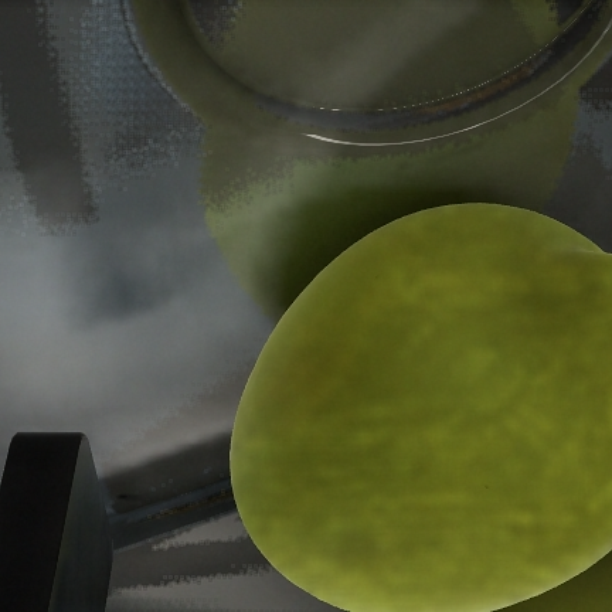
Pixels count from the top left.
[request] Would the tool's pointing direction hit within 0.65 inches of the spot at 264,208? Yes or no?
[reply] no
[request] In the approach direction, what's the distance between the fingertips and the spot at 264,208 in inches? Just the number.
[reply] 0.4
